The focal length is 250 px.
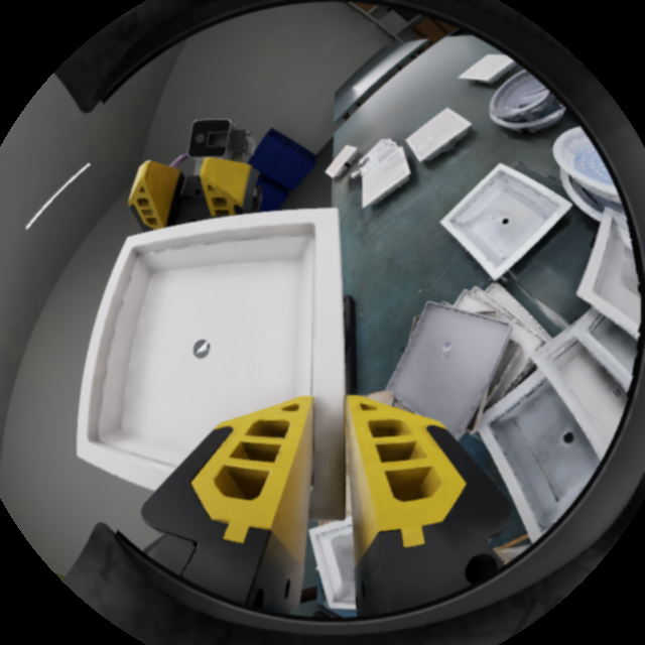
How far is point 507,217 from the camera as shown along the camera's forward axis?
0.261m

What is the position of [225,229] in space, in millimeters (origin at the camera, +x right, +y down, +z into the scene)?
(-54, -51, 126)

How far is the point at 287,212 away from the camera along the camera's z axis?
0.128 m

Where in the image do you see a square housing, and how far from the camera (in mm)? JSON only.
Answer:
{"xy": [503, 184], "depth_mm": 272}

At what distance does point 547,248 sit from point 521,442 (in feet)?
0.747

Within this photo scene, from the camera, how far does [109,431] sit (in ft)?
0.321

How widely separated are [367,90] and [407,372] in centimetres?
185.1

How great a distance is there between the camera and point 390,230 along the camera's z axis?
490 millimetres

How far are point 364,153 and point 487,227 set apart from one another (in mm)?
665

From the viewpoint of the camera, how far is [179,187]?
0.600 ft

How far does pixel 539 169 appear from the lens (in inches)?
9.04

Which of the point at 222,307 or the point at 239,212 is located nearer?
the point at 222,307

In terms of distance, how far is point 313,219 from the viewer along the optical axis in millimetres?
125

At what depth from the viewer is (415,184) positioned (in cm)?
46.8

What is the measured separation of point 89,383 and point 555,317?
0.396 metres

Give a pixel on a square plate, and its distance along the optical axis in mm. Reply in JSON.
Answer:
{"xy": [474, 343], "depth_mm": 221}

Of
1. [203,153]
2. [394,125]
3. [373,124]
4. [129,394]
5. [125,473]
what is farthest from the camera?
[373,124]

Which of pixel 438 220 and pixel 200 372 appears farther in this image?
pixel 438 220

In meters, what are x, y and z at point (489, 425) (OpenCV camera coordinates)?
(0.154, 0.095, 0.184)
